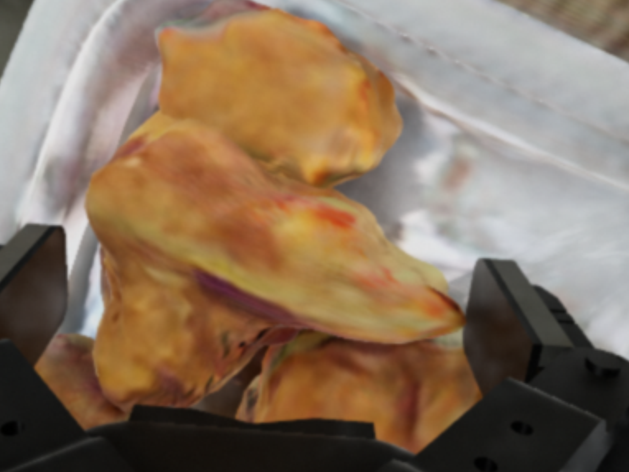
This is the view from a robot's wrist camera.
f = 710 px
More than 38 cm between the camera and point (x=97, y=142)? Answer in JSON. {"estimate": false}
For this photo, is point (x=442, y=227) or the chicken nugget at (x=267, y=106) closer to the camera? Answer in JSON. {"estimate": "chicken nugget at (x=267, y=106)"}
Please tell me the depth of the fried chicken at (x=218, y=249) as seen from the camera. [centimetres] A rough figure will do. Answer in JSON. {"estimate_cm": 13}
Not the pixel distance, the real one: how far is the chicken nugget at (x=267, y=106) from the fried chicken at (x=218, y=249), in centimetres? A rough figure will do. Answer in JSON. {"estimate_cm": 3}
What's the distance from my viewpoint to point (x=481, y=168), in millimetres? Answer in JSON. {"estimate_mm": 186}
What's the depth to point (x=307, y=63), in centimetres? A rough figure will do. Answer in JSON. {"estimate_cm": 14}
